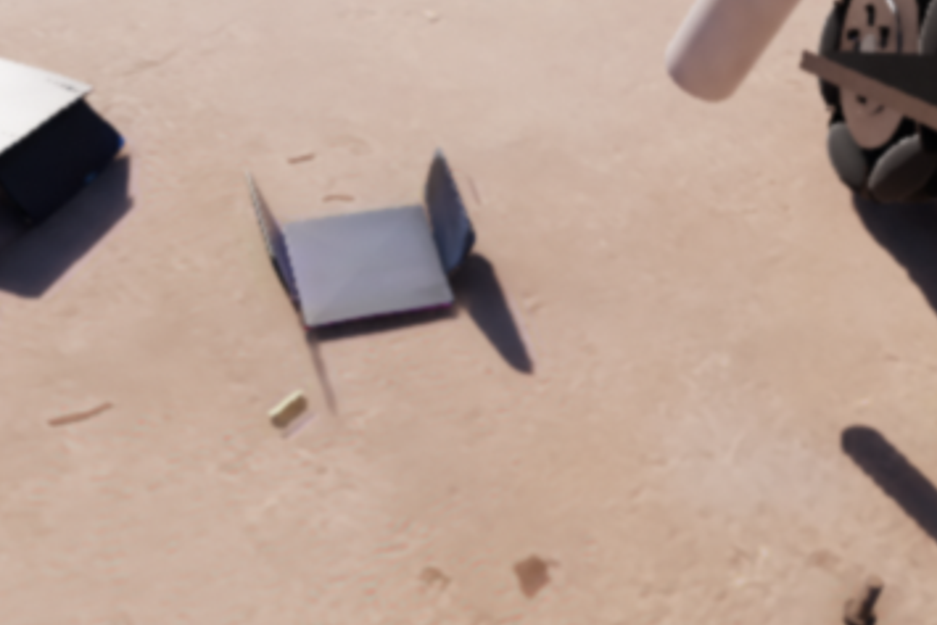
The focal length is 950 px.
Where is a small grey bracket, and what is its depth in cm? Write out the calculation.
Position in the image: (410, 272)
Endpoints: (266, 252), (469, 220)
Span in pixels = sqrt((469 - 266)^2 + (252 - 220)^2) = 206 px
True span: about 8.2 cm
Distance from the camera = focal length * true span / span in pixels = 950 * 8.2 / 206 = 37.8 cm
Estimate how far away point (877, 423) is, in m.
0.385
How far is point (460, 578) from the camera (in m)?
0.313
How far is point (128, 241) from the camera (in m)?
0.415
